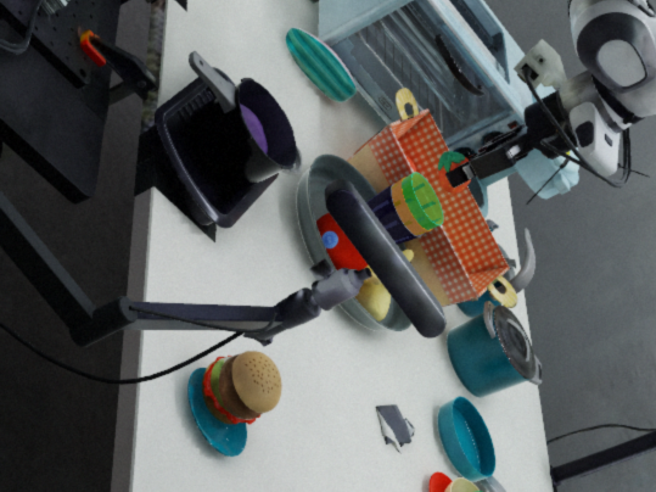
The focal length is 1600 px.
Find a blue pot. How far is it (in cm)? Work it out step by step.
Pixel: (487, 354)
Edges: (462, 324), (512, 387)
Span in the image = √((512 − 462)² + (387 − 324)²) = 80 px
Real span ≈ 11.2 cm
Depth = focal length × real span ÷ span in the image = 1600 × 11.2 ÷ 80 = 224.0 cm
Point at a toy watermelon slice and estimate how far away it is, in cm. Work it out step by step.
Pixel: (321, 67)
Edges: (289, 29), (350, 98)
Span in the image = √((350 − 289)² + (98 − 29)²) = 92 px
Real span ≈ 13.0 cm
Depth = focal length × real span ÷ span in the image = 1600 × 13.0 ÷ 92 = 226.1 cm
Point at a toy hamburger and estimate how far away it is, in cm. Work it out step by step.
Pixel: (226, 395)
Edges: (202, 387), (282, 387)
Span in the image = 282 − 202 = 80 px
Real span ≈ 8.1 cm
Depth = focal length × real span ÷ span in the image = 1600 × 8.1 ÷ 80 = 162.0 cm
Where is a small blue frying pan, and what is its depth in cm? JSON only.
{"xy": [464, 436], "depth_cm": 216.1}
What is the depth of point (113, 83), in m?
3.408
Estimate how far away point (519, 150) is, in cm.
199.0
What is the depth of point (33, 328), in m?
2.783
